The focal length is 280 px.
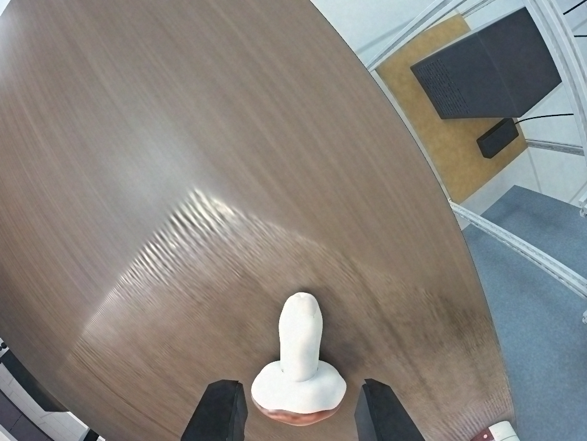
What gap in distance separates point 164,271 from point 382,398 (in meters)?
0.127

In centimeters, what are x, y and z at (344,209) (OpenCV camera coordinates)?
(2.4, -0.5, 13.3)

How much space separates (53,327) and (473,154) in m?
0.896

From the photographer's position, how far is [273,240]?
0.454 feet

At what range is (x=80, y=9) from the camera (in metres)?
0.098

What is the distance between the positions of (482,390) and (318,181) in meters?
0.243

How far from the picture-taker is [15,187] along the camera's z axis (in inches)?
5.12

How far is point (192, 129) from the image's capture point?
122 millimetres

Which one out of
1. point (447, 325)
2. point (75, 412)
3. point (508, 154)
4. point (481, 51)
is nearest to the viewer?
point (447, 325)

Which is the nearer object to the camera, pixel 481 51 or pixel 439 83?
pixel 481 51

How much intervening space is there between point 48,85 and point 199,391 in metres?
0.236

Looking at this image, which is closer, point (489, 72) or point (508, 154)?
point (489, 72)

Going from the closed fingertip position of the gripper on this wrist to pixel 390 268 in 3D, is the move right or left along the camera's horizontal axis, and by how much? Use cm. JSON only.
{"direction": "right", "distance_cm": 4.8}

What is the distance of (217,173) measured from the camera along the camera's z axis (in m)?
0.129

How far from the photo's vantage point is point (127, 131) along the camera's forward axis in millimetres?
122

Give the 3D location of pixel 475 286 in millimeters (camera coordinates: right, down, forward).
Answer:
(114, 42, 147)

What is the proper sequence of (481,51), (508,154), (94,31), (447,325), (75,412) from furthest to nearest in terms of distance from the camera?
(508,154) > (481,51) > (75,412) > (447,325) > (94,31)

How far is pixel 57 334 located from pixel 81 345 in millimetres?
31

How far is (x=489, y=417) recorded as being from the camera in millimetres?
200

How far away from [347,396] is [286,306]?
10.5 centimetres

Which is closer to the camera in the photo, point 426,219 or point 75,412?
point 426,219

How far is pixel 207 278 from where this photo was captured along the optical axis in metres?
0.146

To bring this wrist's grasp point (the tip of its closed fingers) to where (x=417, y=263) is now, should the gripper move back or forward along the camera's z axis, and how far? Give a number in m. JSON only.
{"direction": "forward", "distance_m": 0.037}

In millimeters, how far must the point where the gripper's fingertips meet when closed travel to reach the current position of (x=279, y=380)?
32

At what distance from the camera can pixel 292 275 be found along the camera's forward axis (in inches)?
5.67

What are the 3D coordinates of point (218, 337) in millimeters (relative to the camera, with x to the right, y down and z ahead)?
(-47, 72, 158)

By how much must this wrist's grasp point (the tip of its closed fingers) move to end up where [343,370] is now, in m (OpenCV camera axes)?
(0.029, 0.023, 0.061)
